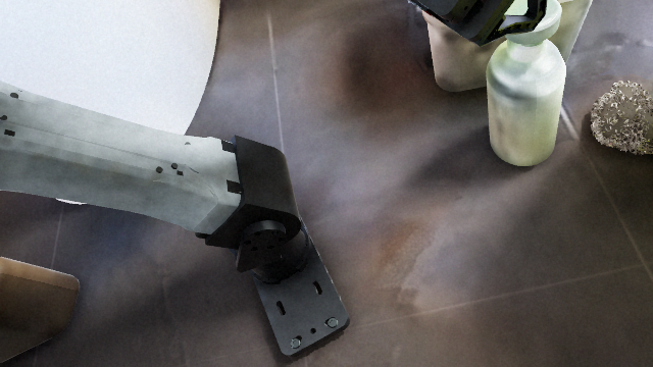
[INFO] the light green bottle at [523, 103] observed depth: 40.7cm
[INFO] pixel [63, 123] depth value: 29.4cm
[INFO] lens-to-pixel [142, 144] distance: 32.4cm
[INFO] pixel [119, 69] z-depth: 52.0cm
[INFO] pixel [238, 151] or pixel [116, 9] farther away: Pixel [116, 9]
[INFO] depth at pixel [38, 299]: 50.5cm
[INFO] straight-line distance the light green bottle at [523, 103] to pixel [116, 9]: 40.6cm
